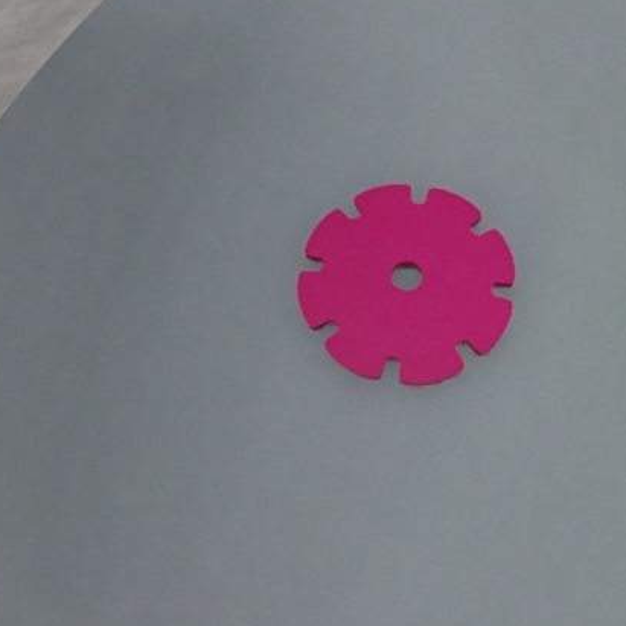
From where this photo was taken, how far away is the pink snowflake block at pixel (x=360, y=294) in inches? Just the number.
3.2
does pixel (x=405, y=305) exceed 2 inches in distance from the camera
yes
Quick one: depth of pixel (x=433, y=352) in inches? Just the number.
3.0
